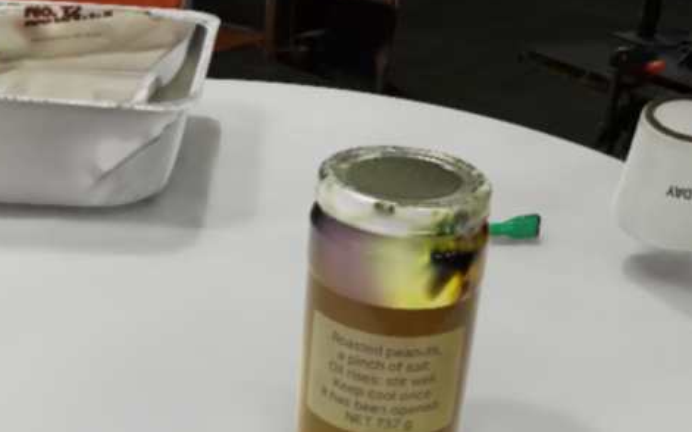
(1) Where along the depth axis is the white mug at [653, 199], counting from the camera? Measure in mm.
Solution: 711
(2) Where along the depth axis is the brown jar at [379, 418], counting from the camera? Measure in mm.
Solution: 471
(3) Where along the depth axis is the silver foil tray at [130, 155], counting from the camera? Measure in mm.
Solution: 759
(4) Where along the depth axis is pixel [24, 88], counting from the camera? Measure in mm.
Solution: 934
